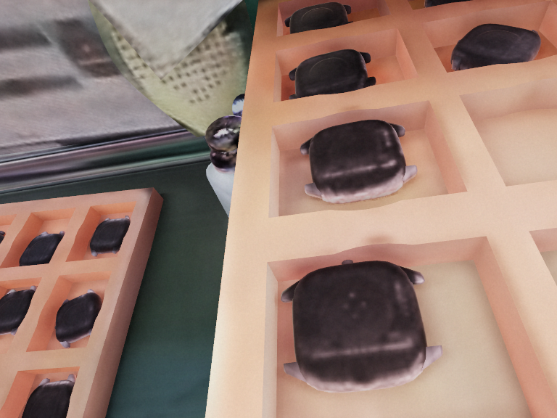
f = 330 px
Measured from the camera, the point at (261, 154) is 6.5 inches away.
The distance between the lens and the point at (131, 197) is 17.1 inches.
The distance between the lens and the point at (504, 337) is 4.2 inches.
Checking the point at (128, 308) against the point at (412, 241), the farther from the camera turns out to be the point at (128, 308).
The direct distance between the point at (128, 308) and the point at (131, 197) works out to 5.4 inches.
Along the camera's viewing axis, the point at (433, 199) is 5.0 inches out.
